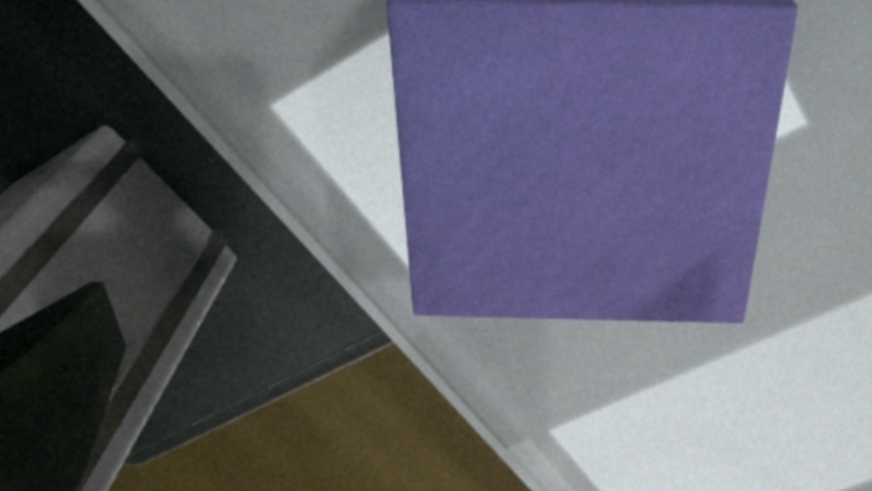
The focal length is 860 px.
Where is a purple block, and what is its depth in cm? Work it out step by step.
Pixel: (575, 29)
Edge pixels: (395, 103), (778, 116)
Size in the image = √((778 - 395)² + (116 - 103)²) = 383 px
Physical size ≈ 5.9 cm
Distance = focal length · physical size / size in the image = 860 · 5.9 / 383 = 13.2 cm
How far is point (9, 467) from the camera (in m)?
0.08
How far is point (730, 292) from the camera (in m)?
0.15
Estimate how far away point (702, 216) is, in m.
0.14
